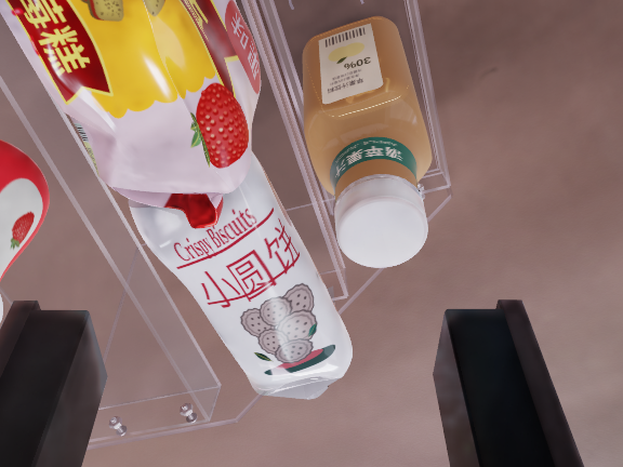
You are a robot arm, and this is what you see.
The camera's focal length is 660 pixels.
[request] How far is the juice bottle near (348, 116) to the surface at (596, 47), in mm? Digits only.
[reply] 192
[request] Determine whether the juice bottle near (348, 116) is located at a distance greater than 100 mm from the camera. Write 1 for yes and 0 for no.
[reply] 1
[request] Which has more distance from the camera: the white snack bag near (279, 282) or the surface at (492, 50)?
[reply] surface at (492, 50)
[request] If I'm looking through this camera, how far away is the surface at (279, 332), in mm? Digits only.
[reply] 304
